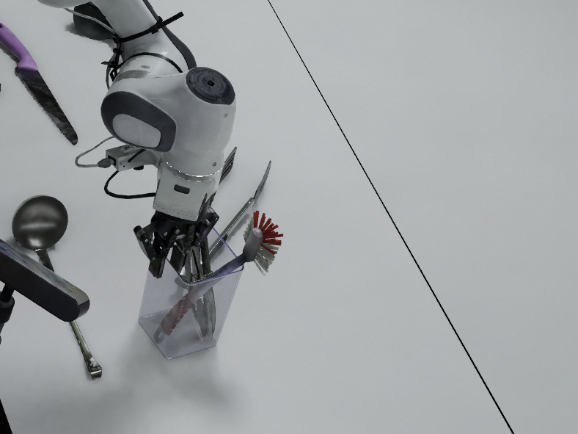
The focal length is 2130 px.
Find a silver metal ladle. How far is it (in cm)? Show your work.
Position in the image: (32, 226)
Endpoints: (11, 223), (62, 236)
Size in pixels = sqrt((62 - 11)**2 + (236 - 223)**2) = 53 px
True size ~ 8.2 cm
Distance = focal length * true size / size in pixels = 2130 * 8.2 / 53 = 329.5 cm
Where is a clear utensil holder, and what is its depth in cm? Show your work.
Position in the image: (188, 316)
Endpoints: (113, 336), (233, 299)
Size in pixels = sqrt((233 - 113)**2 + (336 - 299)**2) = 126 px
True size ~ 19.2 cm
Distance = focal length * true size / size in pixels = 2130 * 19.2 / 126 = 324.6 cm
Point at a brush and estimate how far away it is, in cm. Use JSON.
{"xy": [252, 249], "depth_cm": 308.1}
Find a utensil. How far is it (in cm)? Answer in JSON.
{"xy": [31, 73], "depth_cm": 360.4}
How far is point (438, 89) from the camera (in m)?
3.825
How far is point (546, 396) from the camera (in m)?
3.269
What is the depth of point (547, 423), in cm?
322.4
